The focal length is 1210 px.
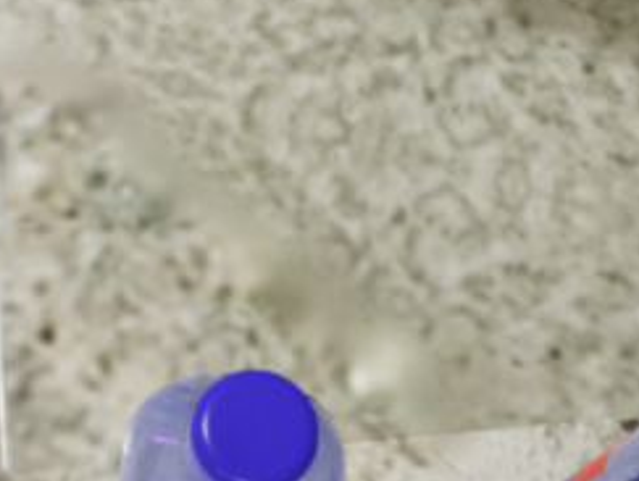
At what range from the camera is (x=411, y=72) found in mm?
549

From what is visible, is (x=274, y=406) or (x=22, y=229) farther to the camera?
(x=22, y=229)

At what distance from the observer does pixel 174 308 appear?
48.0cm

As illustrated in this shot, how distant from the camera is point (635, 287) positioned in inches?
20.49

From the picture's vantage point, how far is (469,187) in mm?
528

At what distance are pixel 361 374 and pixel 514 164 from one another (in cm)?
12.4

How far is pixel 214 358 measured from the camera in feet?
1.556

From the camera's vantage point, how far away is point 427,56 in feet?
1.817

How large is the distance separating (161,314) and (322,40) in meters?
0.151

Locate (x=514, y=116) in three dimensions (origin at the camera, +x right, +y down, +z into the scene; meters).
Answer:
(0.087, -0.055, 0.548)

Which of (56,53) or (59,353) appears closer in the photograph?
(59,353)

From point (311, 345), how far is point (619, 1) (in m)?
0.239

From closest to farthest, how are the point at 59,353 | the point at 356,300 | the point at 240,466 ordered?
the point at 240,466
the point at 59,353
the point at 356,300

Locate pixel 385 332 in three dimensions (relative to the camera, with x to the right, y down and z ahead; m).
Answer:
(0.027, 0.037, 0.492)

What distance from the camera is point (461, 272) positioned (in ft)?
1.671

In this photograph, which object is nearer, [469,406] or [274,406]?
[274,406]

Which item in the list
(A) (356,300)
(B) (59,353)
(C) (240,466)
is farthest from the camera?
(A) (356,300)

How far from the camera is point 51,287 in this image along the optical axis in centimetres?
47.5

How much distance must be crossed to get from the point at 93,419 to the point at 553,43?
276 mm

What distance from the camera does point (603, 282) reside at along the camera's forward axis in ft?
1.703

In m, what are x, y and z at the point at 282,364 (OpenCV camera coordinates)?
(-0.015, 0.049, 0.478)

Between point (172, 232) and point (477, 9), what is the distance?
18.6 centimetres
